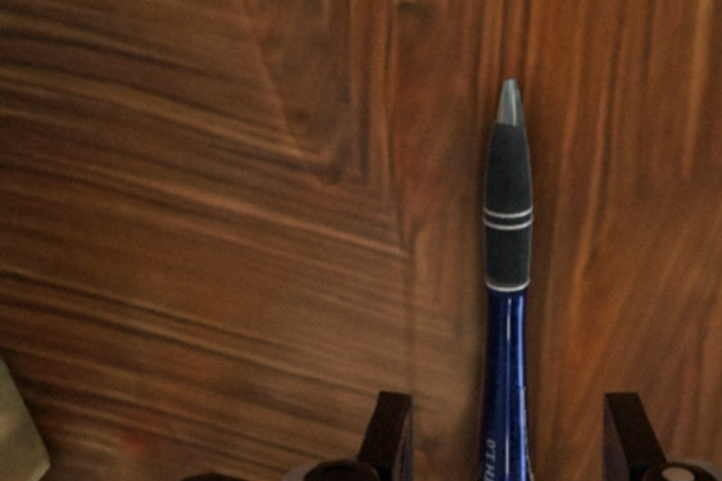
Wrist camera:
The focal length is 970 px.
1. The surface at (385, 259), left or right of the fingertips, and how much?
It's 3.1 cm left.
2. The surface at (162, 475), left or right of the fingertips, and how much?
It's 9.2 cm left.
3. What is the forward (approach-axis) distance from the jaw tips to the surface at (385, 259)?
5.7 cm ahead.
4. For the gripper to line up with the surface at (162, 475), what vertical move in the gripper's frame is needed?
A correction of 3.5 cm down.
